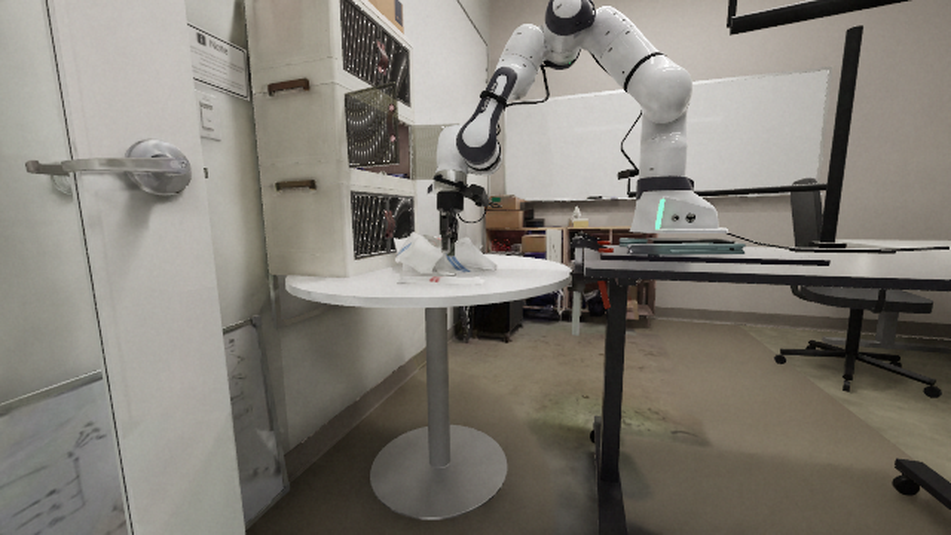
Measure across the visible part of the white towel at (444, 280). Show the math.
Physical span ~ 23.2 cm
Endpoints: (397, 280), (485, 280)
Span in pixels = 485 - 397 = 88 px
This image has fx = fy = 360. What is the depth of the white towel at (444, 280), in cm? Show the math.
Distance from the camera = focal length * physical span / span in pixels = 360 * 23.2 / 88 = 94.9 cm
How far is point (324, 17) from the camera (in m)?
0.955
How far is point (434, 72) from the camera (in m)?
2.251
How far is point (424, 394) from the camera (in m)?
1.894
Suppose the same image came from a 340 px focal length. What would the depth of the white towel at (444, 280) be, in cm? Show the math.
Distance from the camera = focal length * physical span / span in pixels = 340 * 23.2 / 88 = 89.6 cm
